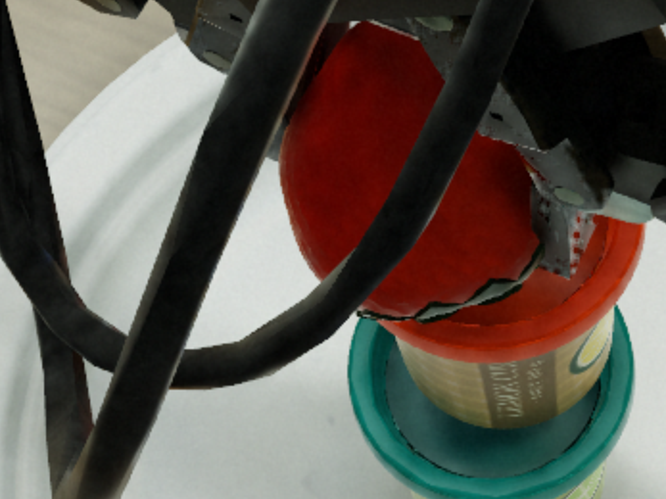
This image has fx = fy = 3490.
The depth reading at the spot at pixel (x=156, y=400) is 0.287 m.
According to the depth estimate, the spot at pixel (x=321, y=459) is 0.671 m from the camera.
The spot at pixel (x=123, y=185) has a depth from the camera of 0.679 m.
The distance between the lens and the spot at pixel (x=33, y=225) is 0.390 m.
